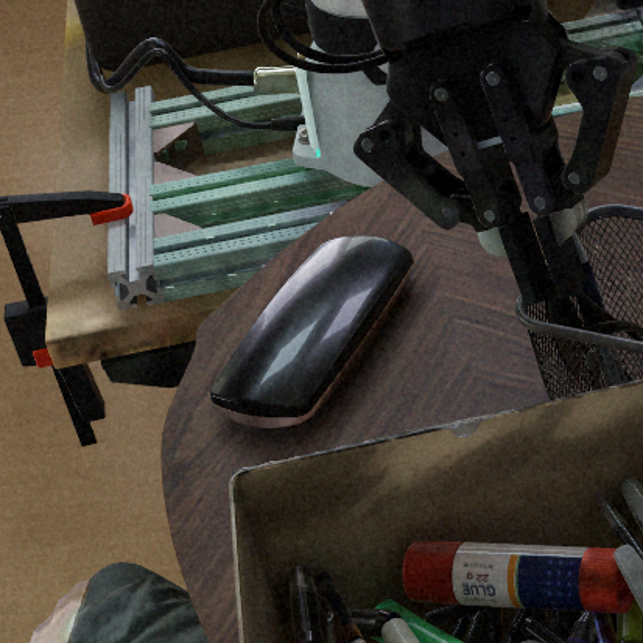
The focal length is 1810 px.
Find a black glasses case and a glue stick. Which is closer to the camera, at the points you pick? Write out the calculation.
Black glasses case: pixel (337, 333), depth: about 98.0 cm
Glue stick: pixel (576, 570), depth: about 74.7 cm
Depths: 74.7 < 98.0
Answer: glue stick
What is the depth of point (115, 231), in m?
1.448
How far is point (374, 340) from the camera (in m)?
1.012
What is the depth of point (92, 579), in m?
1.636
